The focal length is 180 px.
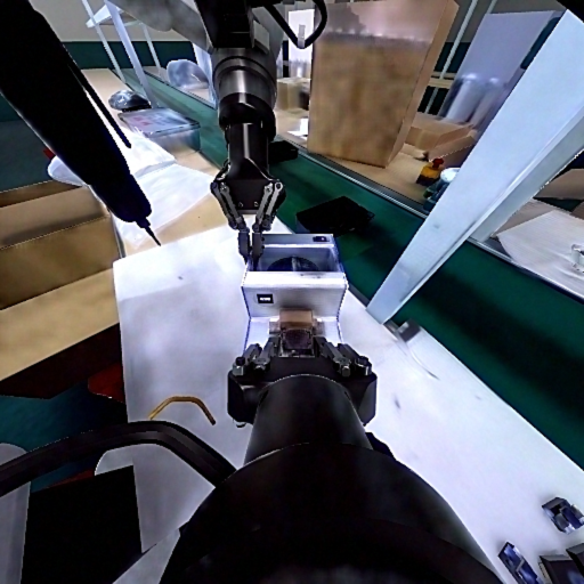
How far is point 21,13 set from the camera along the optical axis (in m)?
0.091

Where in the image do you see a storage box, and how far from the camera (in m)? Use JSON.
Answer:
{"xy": [189, 145], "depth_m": 0.821}

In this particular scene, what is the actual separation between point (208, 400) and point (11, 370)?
2.002 feet

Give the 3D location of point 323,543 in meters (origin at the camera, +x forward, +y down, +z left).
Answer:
(0.028, 0.039, -0.005)

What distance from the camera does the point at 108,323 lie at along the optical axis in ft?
1.750

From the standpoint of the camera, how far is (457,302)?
396 millimetres

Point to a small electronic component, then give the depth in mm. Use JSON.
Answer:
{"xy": [558, 508], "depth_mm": 207}

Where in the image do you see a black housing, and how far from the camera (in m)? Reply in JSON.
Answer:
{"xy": [307, 224], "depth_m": 0.540}

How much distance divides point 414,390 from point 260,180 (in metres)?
0.375

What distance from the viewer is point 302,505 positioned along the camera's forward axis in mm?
29

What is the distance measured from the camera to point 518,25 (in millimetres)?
802

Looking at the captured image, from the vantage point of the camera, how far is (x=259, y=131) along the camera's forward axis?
211 mm

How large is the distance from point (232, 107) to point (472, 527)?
0.534m

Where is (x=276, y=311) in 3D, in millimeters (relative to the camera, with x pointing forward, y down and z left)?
(243, 27, 21)

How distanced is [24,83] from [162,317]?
1.047 ft

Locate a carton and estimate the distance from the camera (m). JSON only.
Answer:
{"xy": [361, 66], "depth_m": 0.604}

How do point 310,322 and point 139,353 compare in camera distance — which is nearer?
point 310,322

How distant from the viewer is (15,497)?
0.159 metres

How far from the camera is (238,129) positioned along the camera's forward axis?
0.672 feet

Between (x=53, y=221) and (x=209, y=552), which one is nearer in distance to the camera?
(x=209, y=552)

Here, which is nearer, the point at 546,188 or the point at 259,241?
the point at 259,241
